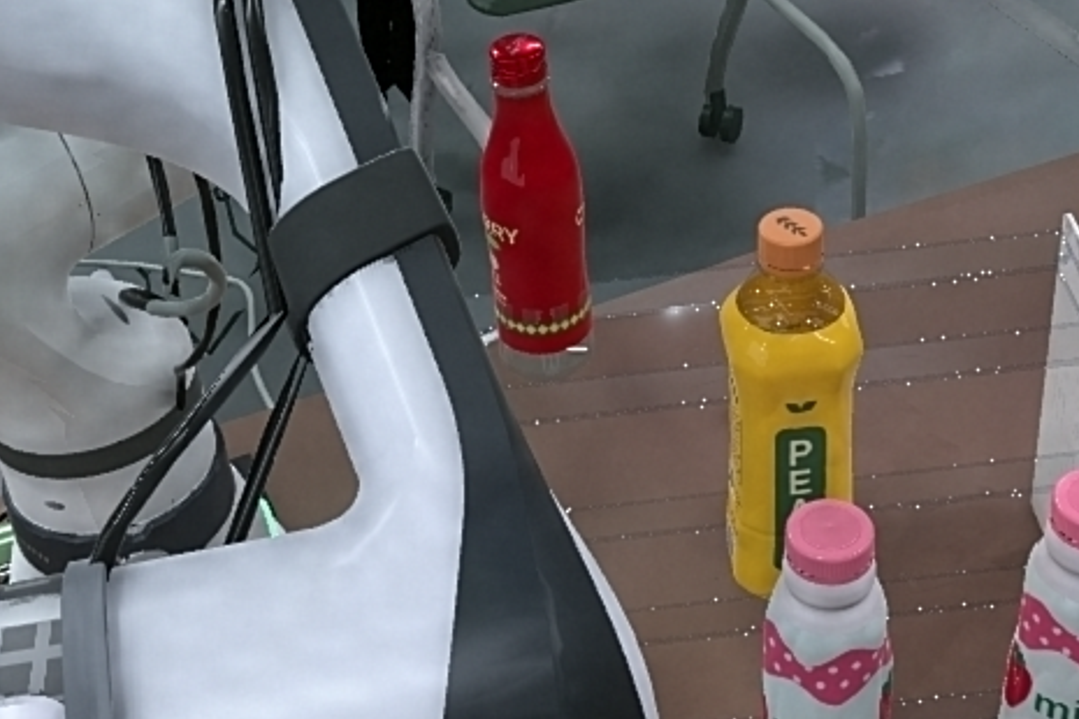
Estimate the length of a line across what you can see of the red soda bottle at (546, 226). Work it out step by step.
Real size ≈ 4.9 cm
Opposite edges: (485, 232), (584, 223)
Apparent size = √((584 − 485)² + (232 − 223)²) = 99 px
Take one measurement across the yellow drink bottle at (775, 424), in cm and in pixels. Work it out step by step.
Real size ≈ 5.8 cm
Opposite edges: (731, 426), (851, 422)
Apparent size = √((851 − 731)² + (426 − 422)²) = 120 px
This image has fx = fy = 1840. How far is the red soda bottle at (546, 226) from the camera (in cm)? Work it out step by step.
Distance = focal length × real size ÷ apparent size = 1840 × 4.9 ÷ 99 = 91.1 cm
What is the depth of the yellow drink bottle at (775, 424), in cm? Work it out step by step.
Distance = focal length × real size ÷ apparent size = 1840 × 5.8 ÷ 120 = 88.9 cm
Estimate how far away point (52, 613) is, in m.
0.37
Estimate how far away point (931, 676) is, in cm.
101.5
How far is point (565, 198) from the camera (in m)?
0.89
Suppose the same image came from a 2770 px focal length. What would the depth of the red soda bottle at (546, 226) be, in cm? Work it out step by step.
Distance = focal length × real size ÷ apparent size = 2770 × 4.9 ÷ 99 = 137.1 cm
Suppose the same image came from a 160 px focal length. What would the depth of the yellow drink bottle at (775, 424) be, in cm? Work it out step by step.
Distance = focal length × real size ÷ apparent size = 160 × 5.8 ÷ 120 = 7.7 cm
